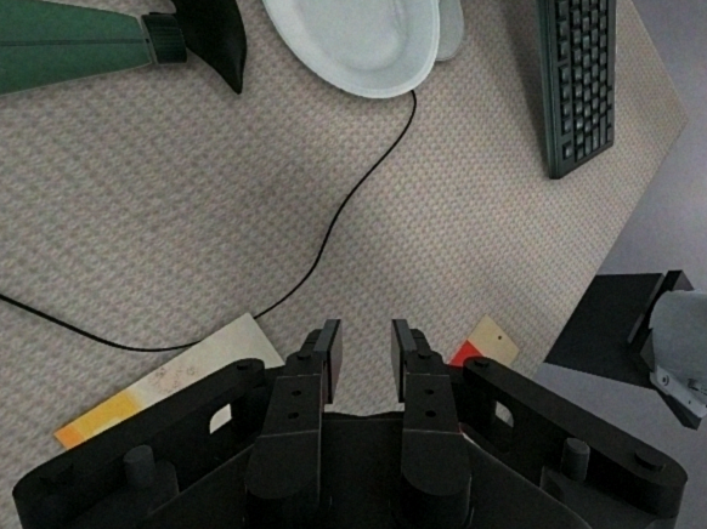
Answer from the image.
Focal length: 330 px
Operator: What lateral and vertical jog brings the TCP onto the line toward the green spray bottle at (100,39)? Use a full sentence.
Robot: The offset is 18.1 centimeters to the left and 17.2 centimeters up.
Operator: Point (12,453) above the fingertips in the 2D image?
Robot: No.
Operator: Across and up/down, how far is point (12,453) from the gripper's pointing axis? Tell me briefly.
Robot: Go 24.9 centimeters to the left and 10.7 centimeters down.
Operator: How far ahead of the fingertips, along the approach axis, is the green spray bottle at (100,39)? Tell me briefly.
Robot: 11.9 centimeters more.
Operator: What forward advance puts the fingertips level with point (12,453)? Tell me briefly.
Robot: Around 6.2 centimeters to go.
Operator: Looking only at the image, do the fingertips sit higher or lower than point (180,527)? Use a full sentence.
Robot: The fingertips are higher in the image.
